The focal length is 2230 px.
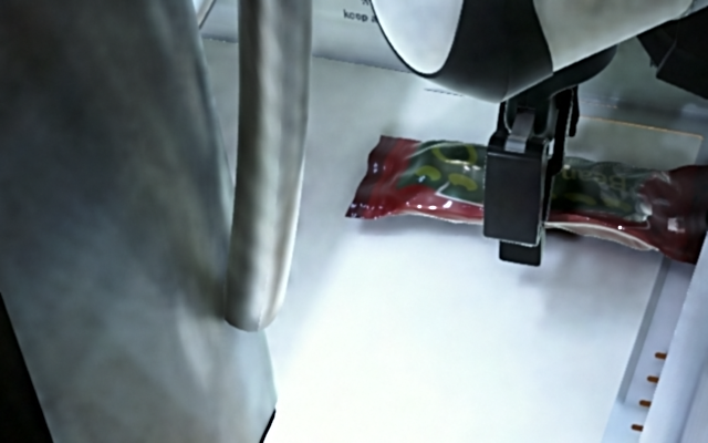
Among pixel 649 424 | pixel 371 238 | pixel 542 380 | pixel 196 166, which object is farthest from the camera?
pixel 371 238

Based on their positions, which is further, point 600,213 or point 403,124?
point 403,124

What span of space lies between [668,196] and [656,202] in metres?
0.012

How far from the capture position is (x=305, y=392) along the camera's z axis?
1.129m

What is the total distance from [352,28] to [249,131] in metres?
0.533

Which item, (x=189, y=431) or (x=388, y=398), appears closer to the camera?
(x=189, y=431)

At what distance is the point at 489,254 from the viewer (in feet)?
3.862

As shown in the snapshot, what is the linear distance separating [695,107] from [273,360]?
277 mm

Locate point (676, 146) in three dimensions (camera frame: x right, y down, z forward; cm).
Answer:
(17.6, -4.1, 121.4)

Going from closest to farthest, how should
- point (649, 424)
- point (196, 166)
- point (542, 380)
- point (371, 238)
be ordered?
1. point (196, 166)
2. point (649, 424)
3. point (542, 380)
4. point (371, 238)

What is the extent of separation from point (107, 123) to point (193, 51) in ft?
0.211

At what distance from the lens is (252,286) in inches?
32.14

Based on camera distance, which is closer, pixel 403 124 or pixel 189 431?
pixel 189 431

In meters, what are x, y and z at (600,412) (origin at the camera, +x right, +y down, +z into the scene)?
(0.122, 0.094, 1.101)

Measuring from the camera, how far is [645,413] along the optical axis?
1.097 meters

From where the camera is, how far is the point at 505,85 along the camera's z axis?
2.877ft

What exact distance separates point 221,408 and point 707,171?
1.394ft

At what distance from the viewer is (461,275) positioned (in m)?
1.169

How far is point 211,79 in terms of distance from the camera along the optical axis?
1289mm

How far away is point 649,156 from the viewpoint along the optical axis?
3.973 ft

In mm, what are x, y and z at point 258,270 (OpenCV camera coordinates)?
(-35, 18, 808)

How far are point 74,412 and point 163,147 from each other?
95 mm

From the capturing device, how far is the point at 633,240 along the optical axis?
1153mm
